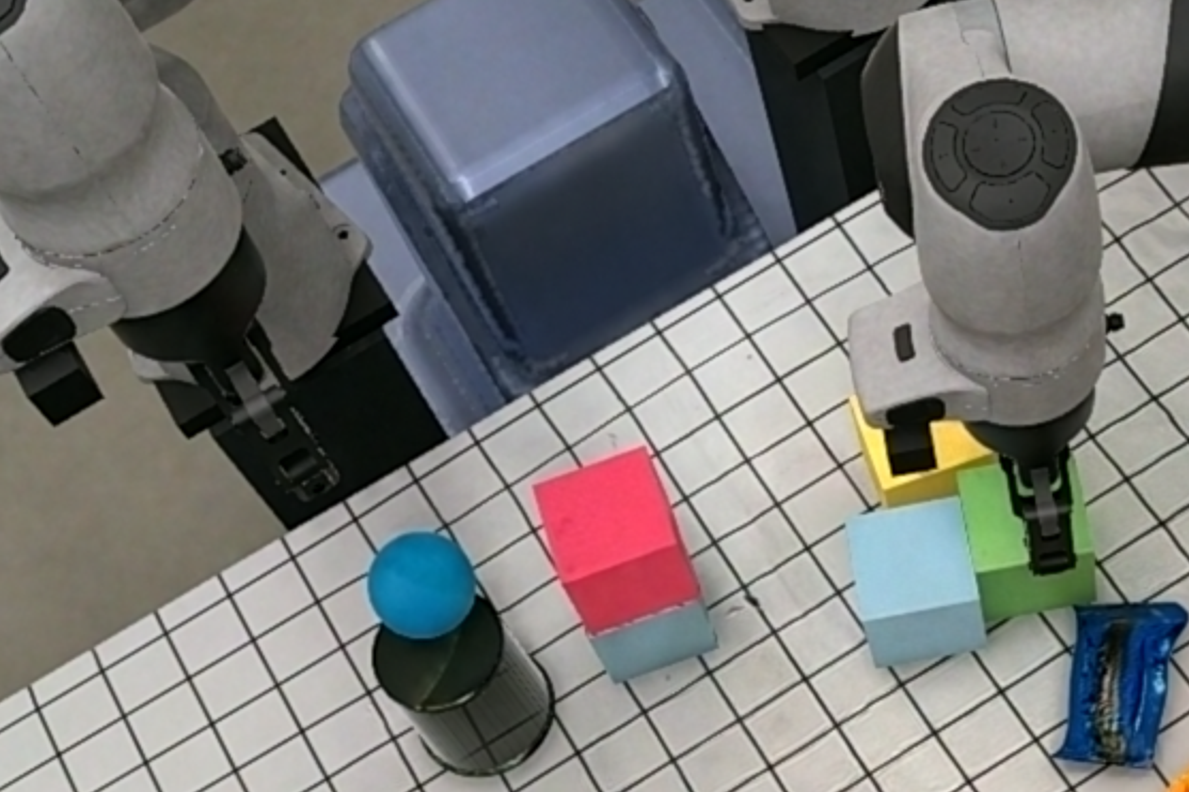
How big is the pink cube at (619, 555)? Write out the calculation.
Real size: about 9.8 cm
Opposite edges: (587, 465), (642, 618)
Size in the image = sqrt((642 - 587)^2 + (618 - 465)^2) = 163 px
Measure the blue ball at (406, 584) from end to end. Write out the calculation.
Real size: about 6.2 cm
Opposite edges: (367, 584), (476, 584)
Size in the image = 476 - 367 = 109 px
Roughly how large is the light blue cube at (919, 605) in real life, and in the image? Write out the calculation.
Real size: about 9.7 cm
Opposite edges: (900, 508), (930, 659)
Size in the image = sqrt((930 - 900)^2 + (659 - 508)^2) = 154 px
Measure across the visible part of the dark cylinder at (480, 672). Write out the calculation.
Real size: about 8.0 cm
Opposite edges: (409, 723), (520, 645)
Size in the image = sqrt((520 - 409)^2 + (723 - 645)^2) = 136 px
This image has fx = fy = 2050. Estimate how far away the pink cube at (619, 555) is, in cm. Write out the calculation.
Depth = focal length * real size / size in the image = 2050 * 9.8 / 163 = 123.3 cm
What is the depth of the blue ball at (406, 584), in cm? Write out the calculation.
Depth = focal length * real size / size in the image = 2050 * 6.2 / 109 = 116.6 cm
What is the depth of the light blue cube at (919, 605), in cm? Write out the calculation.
Depth = focal length * real size / size in the image = 2050 * 9.7 / 154 = 129.1 cm
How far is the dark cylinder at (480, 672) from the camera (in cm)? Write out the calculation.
Depth = focal length * real size / size in the image = 2050 * 8.0 / 136 = 120.6 cm
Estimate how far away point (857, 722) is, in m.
1.253
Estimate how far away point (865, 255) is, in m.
1.393
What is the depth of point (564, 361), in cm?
163.1
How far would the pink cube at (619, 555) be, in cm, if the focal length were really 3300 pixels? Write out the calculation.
Depth = focal length * real size / size in the image = 3300 * 9.8 / 163 = 198.4 cm
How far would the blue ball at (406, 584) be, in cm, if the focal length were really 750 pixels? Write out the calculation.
Depth = focal length * real size / size in the image = 750 * 6.2 / 109 = 42.7 cm
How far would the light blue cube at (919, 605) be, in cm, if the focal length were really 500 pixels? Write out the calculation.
Depth = focal length * real size / size in the image = 500 * 9.7 / 154 = 31.5 cm
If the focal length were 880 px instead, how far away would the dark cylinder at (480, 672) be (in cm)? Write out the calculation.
Depth = focal length * real size / size in the image = 880 * 8.0 / 136 = 51.8 cm
